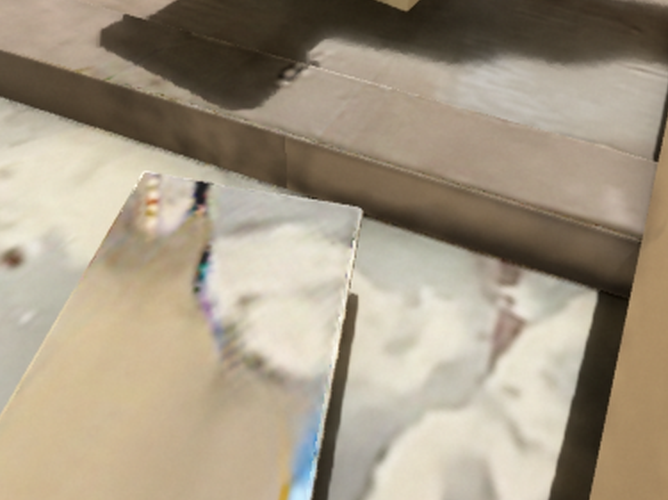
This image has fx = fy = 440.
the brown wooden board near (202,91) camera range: 14 cm
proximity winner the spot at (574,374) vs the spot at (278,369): The spot at (278,369)
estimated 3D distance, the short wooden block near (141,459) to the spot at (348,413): 6 cm
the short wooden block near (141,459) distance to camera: 6 cm
